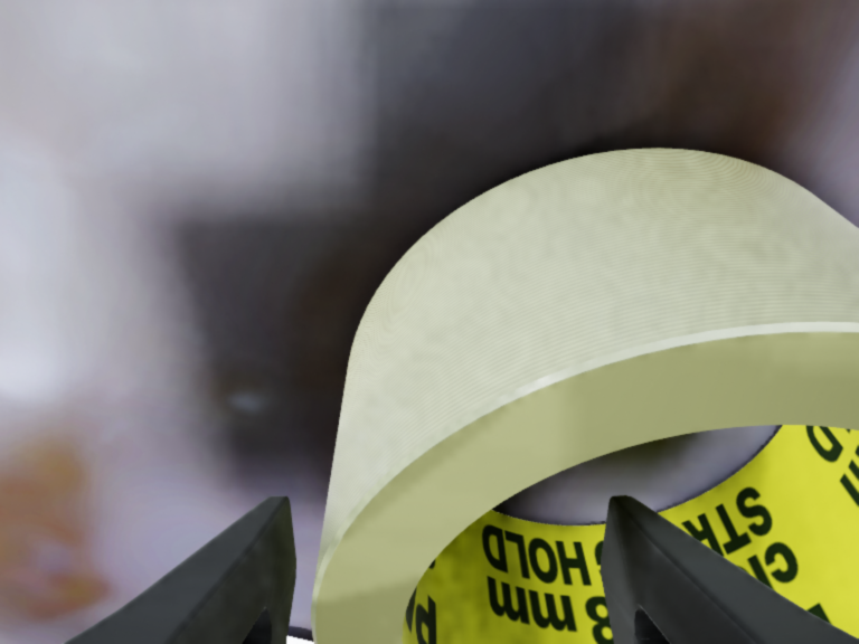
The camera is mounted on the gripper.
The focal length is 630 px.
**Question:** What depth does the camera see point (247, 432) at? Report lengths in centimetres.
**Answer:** 12.9 cm

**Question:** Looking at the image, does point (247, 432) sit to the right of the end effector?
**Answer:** no

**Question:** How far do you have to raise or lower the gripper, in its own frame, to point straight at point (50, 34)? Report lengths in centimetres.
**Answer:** 6.6 cm up

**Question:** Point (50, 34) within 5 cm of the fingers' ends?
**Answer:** no

